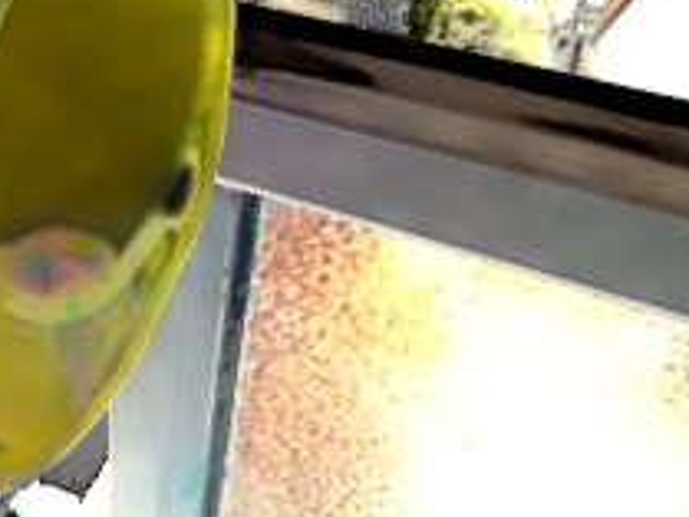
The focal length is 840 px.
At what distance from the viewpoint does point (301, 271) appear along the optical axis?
0.428 m

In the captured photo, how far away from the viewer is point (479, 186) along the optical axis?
0.327 metres

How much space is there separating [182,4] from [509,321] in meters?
0.241

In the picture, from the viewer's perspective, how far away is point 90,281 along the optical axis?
0.803ft

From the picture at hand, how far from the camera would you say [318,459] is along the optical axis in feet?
1.640

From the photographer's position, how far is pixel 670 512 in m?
0.448

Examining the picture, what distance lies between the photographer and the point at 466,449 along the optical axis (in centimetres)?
46.3

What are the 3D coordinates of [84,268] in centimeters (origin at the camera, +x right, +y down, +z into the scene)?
(-8.0, 0.3, 24.6)

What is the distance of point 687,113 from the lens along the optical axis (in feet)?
1.123

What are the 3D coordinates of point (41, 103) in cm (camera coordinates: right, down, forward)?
(-9.4, -4.8, 24.7)

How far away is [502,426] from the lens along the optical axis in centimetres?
44.7

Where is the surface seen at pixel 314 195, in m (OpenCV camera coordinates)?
(-0.014, -0.026, 0.346)

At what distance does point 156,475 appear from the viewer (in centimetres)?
49.4
